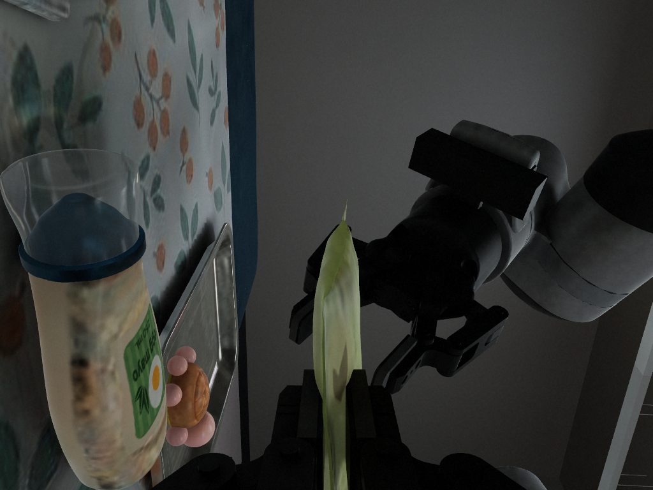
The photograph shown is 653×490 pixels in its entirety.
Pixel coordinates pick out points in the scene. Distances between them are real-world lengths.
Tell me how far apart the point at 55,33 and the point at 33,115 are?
0.042 meters

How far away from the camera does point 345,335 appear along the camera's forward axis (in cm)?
16.7

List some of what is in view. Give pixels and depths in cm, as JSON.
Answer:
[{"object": "toy turtle", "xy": [196, 425], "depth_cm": 45.6}, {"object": "mayonnaise bottle", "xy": [95, 339], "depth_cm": 23.2}]

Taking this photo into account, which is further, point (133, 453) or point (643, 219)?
point (643, 219)

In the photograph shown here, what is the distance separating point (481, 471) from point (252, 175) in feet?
2.371

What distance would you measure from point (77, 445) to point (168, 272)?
0.203 m

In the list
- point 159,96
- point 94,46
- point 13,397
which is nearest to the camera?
point 13,397

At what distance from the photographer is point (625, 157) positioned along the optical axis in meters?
0.426

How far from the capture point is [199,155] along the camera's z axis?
1.698 feet

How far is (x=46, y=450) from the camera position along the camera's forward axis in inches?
10.41

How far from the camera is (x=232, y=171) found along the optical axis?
2.227 ft

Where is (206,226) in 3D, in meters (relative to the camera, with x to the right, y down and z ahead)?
(-0.115, -0.017, 0.556)

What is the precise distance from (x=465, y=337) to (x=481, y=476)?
0.226m

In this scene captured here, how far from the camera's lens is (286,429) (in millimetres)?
156

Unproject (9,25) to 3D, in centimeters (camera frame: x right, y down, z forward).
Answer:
(-12.1, -8.4, 22.1)

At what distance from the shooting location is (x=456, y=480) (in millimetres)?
130

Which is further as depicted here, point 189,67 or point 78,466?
point 189,67

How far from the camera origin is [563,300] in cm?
48.6
